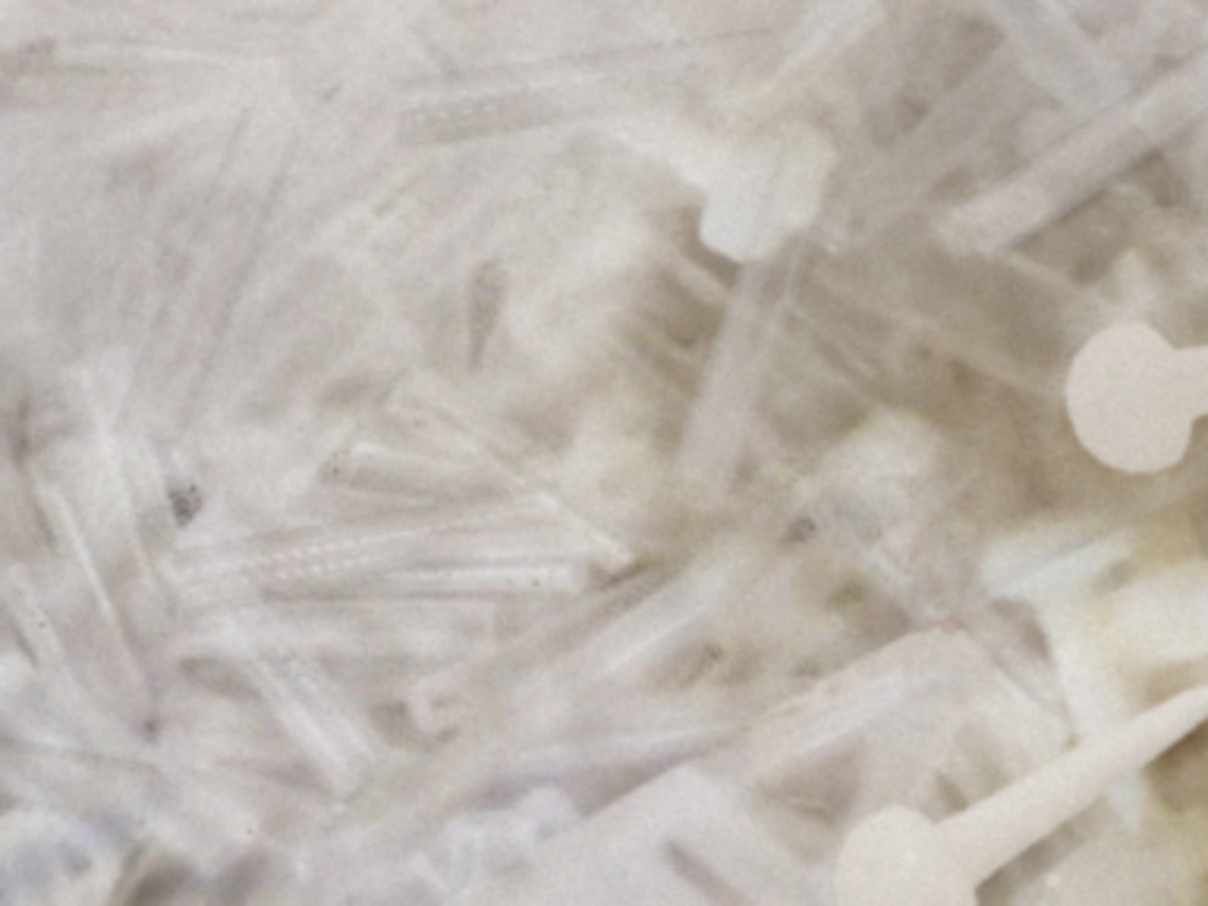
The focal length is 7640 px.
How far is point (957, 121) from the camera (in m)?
0.827
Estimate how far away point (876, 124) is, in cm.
82.7
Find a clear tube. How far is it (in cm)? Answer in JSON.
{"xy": [454, 530], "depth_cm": 80.2}
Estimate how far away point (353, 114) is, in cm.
83.4
